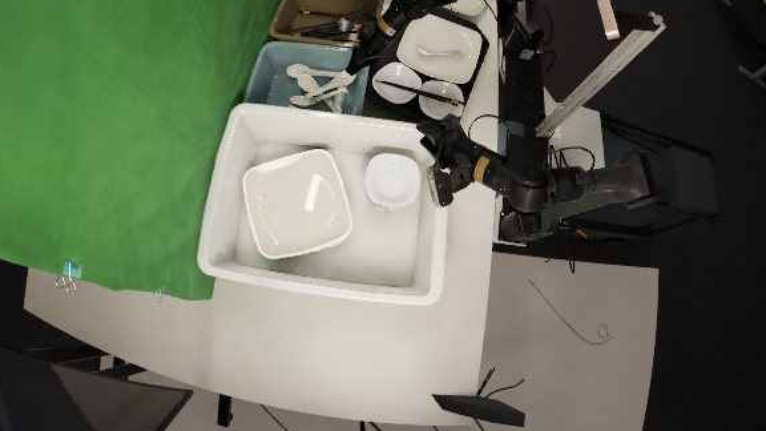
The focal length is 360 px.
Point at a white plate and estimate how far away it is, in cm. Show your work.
Pixel: (434, 67)
Opposite edges: (403, 35), (477, 62)
Size in pixels = √((477 − 403)² + (62 − 35)²) = 79 px
Physical size ≈ 24.2 cm
Distance = focal length × physical size ÷ size in pixels = 360 × 24.2 ÷ 79 = 110.3 cm
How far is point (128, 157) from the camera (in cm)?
41.2
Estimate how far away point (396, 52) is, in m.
1.009
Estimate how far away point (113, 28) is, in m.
0.324
